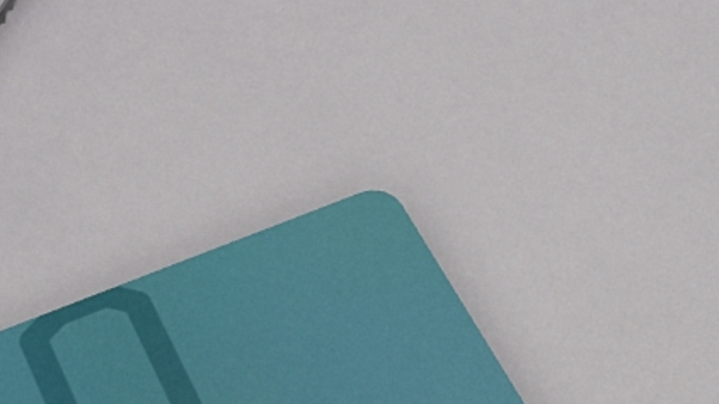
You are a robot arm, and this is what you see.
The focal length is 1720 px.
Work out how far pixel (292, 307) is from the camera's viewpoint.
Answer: Roughly 16.8 centimetres from the viewpoint.
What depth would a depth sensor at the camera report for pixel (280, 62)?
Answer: Estimated at 19.0 centimetres.
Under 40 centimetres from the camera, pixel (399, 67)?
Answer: Yes.
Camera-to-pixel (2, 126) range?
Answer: 18.4 centimetres, roughly.
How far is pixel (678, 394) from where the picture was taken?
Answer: Depth: 16.6 centimetres.
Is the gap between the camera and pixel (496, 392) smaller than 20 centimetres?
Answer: Yes.
